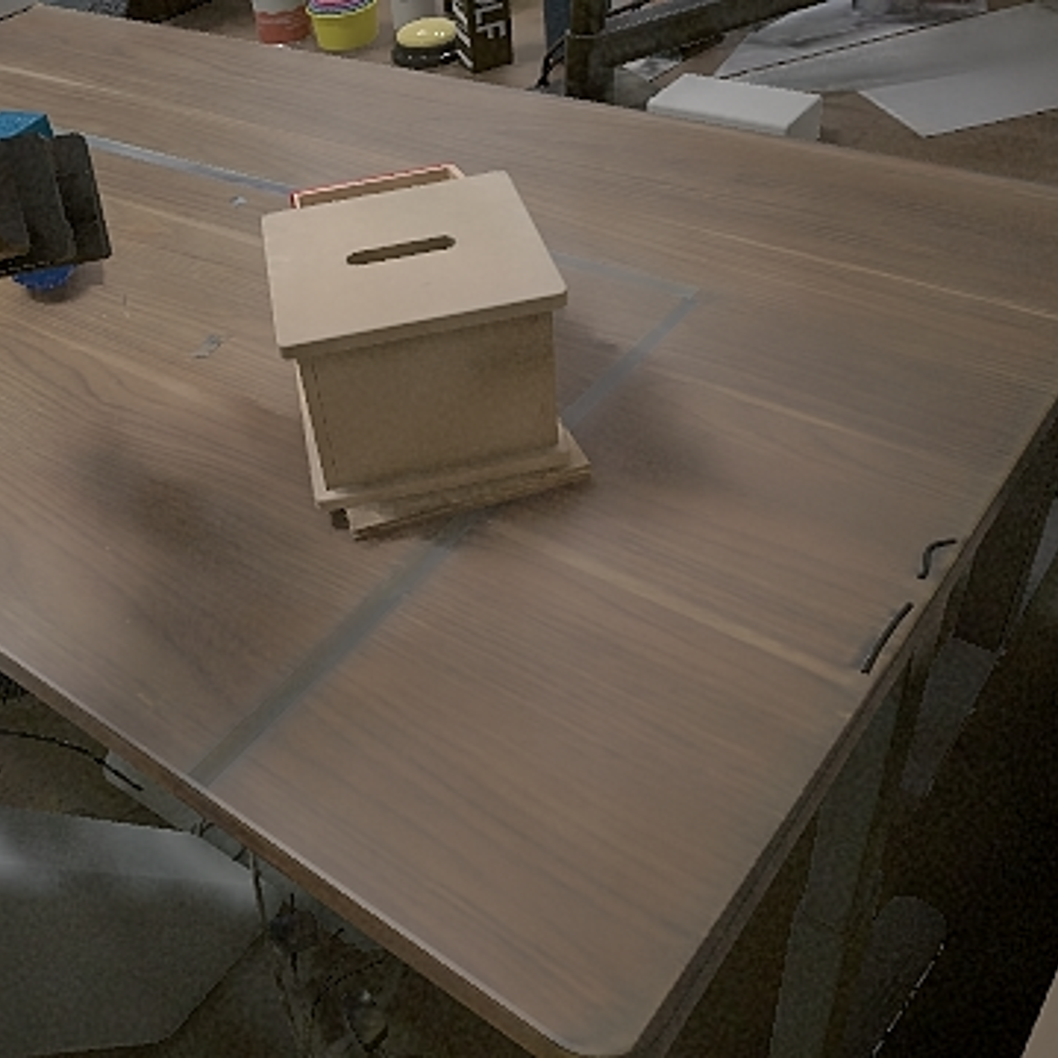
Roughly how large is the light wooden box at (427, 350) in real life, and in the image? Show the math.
Actual size: about 18.0 cm
Edges: (397, 191), (454, 487)
Apparent size = sqrt((454 - 397)^2 + (487 - 191)^2) = 301 px
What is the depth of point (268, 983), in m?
1.39
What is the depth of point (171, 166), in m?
1.07
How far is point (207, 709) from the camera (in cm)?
56.7
